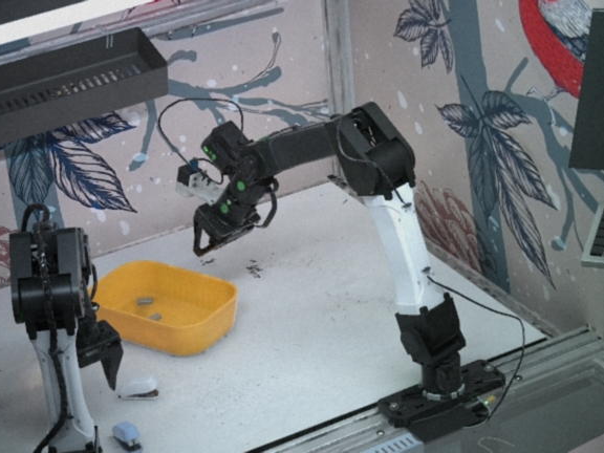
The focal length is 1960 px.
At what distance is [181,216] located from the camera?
11.936 feet

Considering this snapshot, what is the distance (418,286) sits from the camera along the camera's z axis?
2.94 m

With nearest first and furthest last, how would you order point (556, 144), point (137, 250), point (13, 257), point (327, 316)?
point (13, 257)
point (556, 144)
point (327, 316)
point (137, 250)

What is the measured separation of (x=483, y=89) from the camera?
3.21 meters

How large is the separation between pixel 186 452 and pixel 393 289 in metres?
0.56

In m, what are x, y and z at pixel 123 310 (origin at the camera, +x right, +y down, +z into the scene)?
(-0.305, 0.144, 3.347)

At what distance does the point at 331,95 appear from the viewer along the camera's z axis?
12.117 feet

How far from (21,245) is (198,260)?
35.30 inches

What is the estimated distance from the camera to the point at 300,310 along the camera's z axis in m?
3.31

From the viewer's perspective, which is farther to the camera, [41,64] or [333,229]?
[333,229]

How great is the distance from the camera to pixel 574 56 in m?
2.96

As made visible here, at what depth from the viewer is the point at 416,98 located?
3.42 m

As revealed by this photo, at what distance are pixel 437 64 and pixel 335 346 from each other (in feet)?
1.68

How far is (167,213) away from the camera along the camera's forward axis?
11.879 ft

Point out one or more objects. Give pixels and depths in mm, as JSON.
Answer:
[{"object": "blue stapler", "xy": [128, 434], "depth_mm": 2955}, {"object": "white stapler", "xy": [148, 389], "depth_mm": 3087}, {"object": "yellow container", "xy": [208, 317], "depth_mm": 3180}]

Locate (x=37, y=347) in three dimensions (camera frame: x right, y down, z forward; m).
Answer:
(-0.354, 0.162, 2.621)

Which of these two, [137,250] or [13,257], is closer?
[13,257]

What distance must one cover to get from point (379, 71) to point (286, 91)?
208 mm
